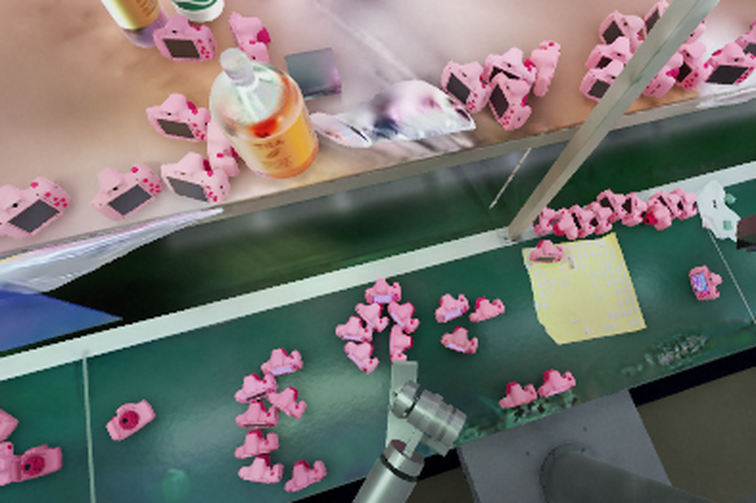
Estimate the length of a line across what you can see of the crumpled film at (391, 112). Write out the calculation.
Actual size: about 7.9 cm
Edge pixels: (387, 88), (396, 139)
Size in pixels = sqrt((396 - 387)^2 + (139 - 88)^2) = 52 px
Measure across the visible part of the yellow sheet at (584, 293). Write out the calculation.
Actual size: about 23.8 cm
Edge pixels: (571, 242), (595, 337)
Size in pixels = sqrt((595 - 571)^2 + (337 - 242)^2) = 98 px
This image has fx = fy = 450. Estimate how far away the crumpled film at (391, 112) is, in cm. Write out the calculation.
Depth = focal length * actual size / size in pixels = 450 * 7.9 / 52 = 68.4 cm
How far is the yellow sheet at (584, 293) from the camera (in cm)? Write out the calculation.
Depth = focal length * actual size / size in pixels = 450 * 23.8 / 98 = 109.3 cm
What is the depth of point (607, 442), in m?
1.31
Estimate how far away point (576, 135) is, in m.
0.72
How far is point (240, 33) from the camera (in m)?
0.65
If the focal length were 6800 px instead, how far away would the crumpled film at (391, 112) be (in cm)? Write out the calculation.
Depth = focal length * actual size / size in pixels = 6800 * 7.9 / 52 = 1033.1 cm
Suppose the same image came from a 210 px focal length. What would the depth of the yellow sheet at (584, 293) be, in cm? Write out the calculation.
Depth = focal length * actual size / size in pixels = 210 * 23.8 / 98 = 51.0 cm
